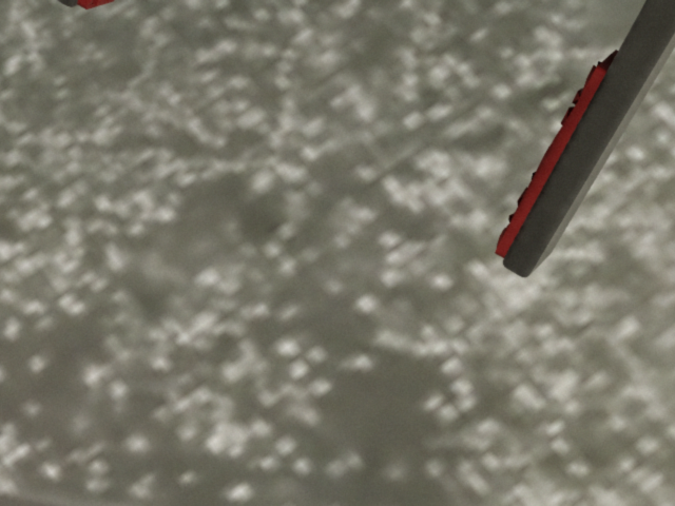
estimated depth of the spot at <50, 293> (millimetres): 1194
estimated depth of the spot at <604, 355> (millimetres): 1194
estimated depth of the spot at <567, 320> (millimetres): 1200
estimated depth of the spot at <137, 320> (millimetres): 1191
